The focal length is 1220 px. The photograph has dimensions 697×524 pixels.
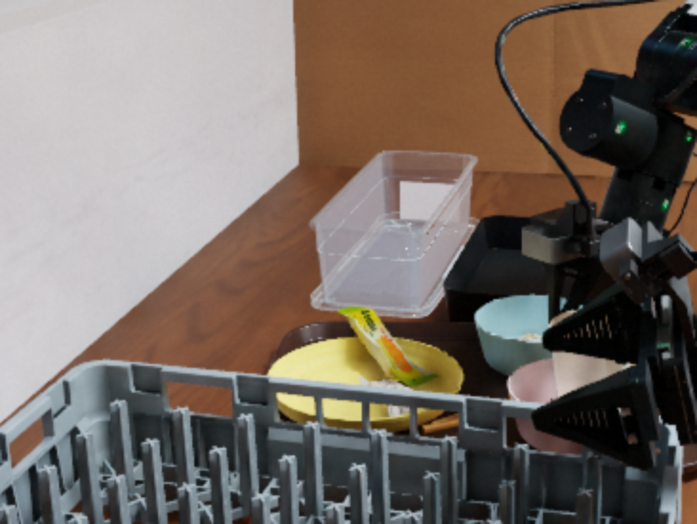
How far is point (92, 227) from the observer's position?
1303mm

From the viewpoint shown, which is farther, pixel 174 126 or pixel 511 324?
pixel 174 126

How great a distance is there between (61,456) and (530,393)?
0.410 meters

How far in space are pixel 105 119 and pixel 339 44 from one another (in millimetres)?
654

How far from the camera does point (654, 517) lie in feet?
2.979

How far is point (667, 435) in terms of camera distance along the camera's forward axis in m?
0.884

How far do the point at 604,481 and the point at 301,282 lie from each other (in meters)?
0.612

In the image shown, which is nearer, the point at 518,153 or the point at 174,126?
the point at 174,126

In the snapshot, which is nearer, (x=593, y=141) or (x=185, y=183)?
(x=593, y=141)

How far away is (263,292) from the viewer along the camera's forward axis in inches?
56.83

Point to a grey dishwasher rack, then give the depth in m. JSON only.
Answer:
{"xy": [549, 494], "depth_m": 0.948}

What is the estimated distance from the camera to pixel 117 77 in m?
1.335

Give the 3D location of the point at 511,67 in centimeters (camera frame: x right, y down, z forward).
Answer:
(24.5, -29.3, 182.8)

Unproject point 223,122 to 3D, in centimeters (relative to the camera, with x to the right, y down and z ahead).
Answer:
(-16.7, -18.7, 164.6)

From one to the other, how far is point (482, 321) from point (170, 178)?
462mm

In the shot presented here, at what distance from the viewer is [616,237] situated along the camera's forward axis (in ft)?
2.516

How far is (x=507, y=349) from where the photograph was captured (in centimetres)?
116.8

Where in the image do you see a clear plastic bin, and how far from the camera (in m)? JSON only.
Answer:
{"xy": [362, 263], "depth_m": 1.342}

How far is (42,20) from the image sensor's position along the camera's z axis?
46.35 inches
